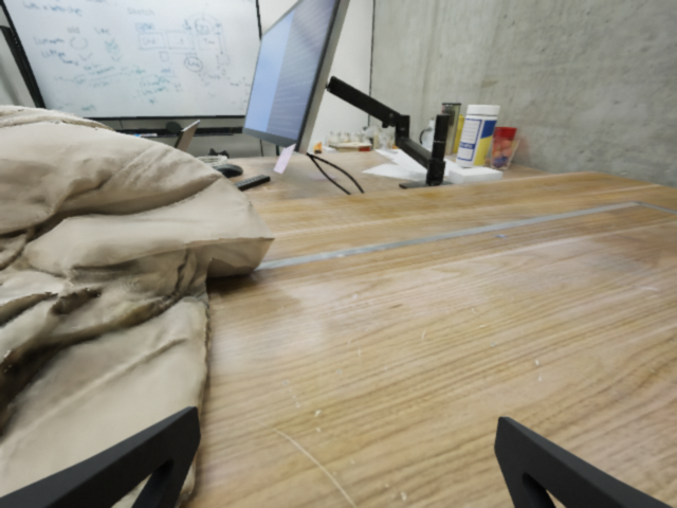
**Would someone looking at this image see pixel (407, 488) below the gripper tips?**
Yes

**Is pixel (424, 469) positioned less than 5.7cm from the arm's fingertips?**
No

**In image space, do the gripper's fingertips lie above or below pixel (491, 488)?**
Above

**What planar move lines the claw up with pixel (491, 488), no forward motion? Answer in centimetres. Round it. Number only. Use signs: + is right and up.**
[9, -10]

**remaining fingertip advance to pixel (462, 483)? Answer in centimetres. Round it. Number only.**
6

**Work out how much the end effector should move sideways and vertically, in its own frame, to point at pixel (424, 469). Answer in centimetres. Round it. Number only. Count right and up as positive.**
[5, -9]

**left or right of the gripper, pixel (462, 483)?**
right

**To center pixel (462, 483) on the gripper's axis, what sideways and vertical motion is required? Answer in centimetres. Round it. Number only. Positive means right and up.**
[7, -10]

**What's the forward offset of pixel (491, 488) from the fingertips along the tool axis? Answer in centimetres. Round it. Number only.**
6

